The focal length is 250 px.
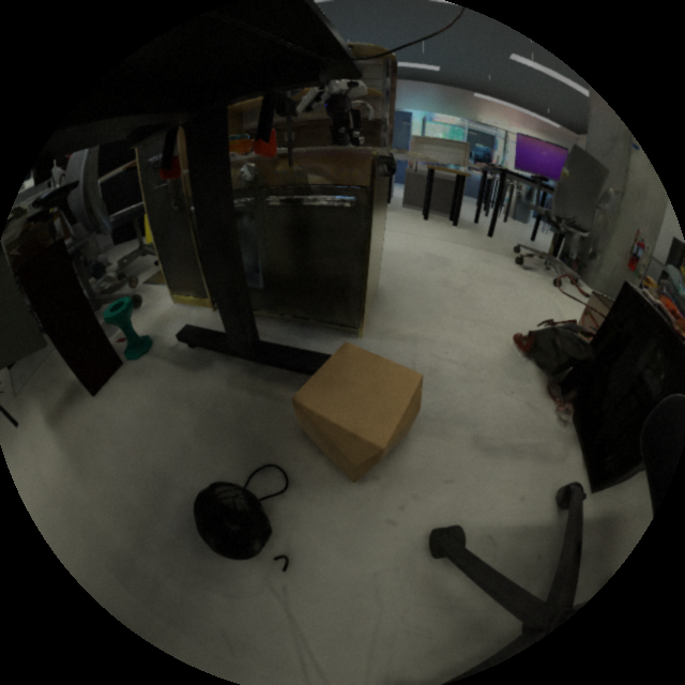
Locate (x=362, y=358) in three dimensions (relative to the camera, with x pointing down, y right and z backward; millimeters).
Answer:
(30, 39, -482)

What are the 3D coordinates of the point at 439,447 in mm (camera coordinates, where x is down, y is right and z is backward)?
(248, 228, -513)

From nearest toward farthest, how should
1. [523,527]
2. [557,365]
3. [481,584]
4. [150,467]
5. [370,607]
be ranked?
[481,584]
[370,607]
[523,527]
[150,467]
[557,365]

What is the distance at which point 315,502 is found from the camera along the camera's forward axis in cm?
42.1

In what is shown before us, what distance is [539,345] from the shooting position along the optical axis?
71.3 centimetres

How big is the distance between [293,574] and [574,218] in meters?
2.16

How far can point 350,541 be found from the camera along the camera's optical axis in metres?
0.36

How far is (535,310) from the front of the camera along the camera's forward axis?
3.301 feet

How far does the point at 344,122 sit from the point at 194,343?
780 millimetres

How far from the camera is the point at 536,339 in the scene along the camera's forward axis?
74.0 cm

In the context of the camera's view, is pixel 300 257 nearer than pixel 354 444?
No

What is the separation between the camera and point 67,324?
415mm

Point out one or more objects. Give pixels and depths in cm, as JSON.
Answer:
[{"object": "grey chair", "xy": [571, 207], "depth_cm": 101.3}, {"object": "cabinet door", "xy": [308, 242], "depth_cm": 63.8}, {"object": "brown faceted cube", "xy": [361, 428], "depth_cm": 36.5}, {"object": "office chair", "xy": [480, 572], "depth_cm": 22.4}]

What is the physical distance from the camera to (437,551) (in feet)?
0.99

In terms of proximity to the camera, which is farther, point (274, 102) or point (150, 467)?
point (150, 467)

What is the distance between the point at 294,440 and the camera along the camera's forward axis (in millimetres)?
528

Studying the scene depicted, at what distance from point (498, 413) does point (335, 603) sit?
1.995ft

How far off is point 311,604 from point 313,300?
786 mm
